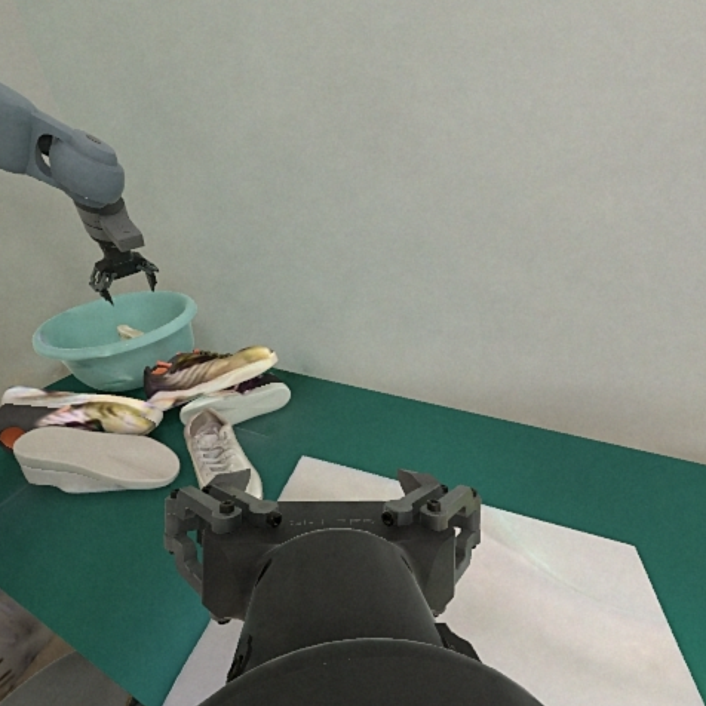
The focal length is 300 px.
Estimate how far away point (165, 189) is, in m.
0.854
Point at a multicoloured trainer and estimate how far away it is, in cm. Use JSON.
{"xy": [183, 374], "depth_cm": 60.8}
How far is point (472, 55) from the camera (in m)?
0.493
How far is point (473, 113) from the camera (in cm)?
52.8
